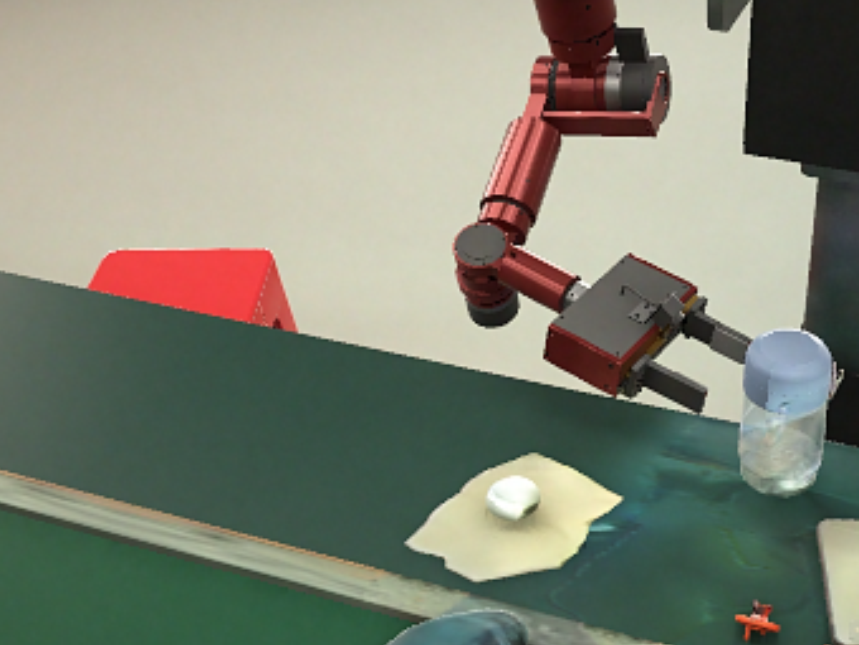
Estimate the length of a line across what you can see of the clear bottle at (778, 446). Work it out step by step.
Real size: about 7.7 cm
Opposite edges: (740, 442), (823, 452)
Apparent size = sqrt((823 - 740)^2 + (452 - 442)^2) = 84 px
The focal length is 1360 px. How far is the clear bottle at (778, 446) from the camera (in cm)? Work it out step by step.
Distance = focal length * real size / apparent size = 1360 * 7.7 / 84 = 124.7 cm
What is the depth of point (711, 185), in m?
3.230
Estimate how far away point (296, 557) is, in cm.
122.8
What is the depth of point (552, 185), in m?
3.247
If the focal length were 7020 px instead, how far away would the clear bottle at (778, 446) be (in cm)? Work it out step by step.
Distance = focal length * real size / apparent size = 7020 * 7.7 / 84 = 643.5 cm
